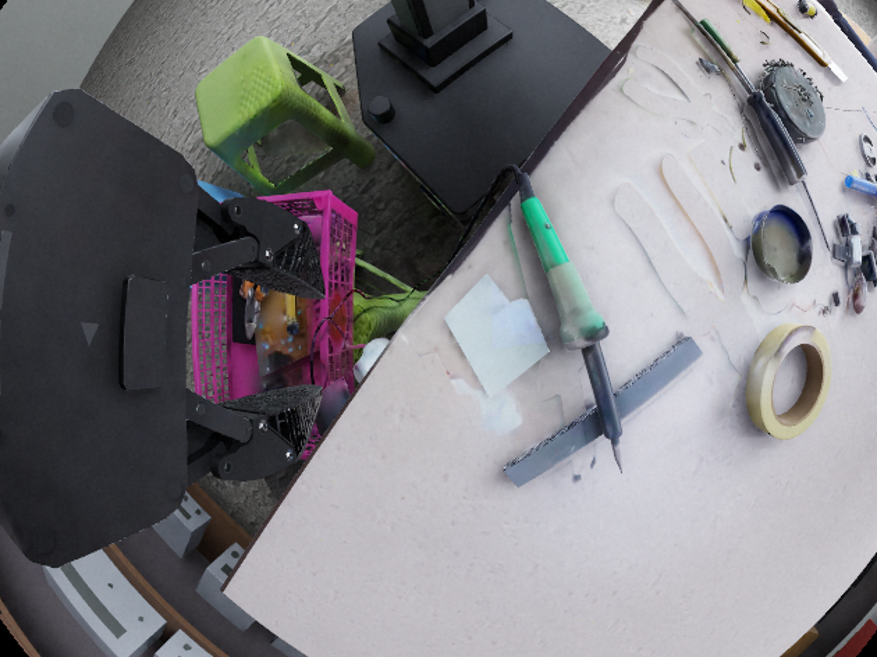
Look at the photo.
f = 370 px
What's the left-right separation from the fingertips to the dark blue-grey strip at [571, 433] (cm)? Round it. right 15
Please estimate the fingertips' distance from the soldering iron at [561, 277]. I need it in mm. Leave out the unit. 153
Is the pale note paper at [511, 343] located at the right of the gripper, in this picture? yep
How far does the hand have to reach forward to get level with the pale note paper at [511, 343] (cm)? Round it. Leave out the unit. 7
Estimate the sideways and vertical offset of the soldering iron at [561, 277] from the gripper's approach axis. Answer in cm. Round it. right 14 / up 4
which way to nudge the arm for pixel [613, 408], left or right right
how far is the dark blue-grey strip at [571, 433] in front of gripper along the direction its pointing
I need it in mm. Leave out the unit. 70
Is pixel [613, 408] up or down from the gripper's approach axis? down
